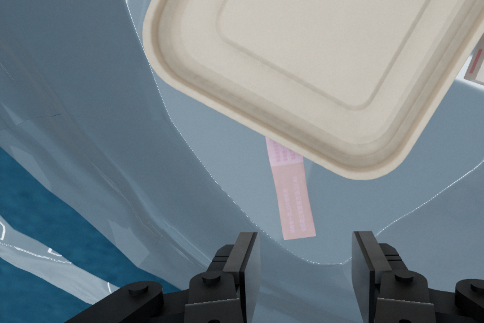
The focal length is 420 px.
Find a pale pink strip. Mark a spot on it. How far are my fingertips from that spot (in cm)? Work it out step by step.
Where the fingertips would meet: pixel (306, 261), depth: about 15.5 cm
Pale pink strip: pixel (301, 215), depth: about 23.0 cm
Forward = object depth - fingertip depth = 23.0 - 15.5 = 7.5 cm
Right of the fingertips: about 0.0 cm
Down from the fingertips: about -1.0 cm
Distance = sqrt(forward^2 + right^2 + down^2) = sqrt(7.5^2 + 0.0^2 + (-1.0)^2) = 7.6 cm
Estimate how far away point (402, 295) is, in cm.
10.5
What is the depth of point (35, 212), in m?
0.24
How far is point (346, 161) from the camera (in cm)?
19.3
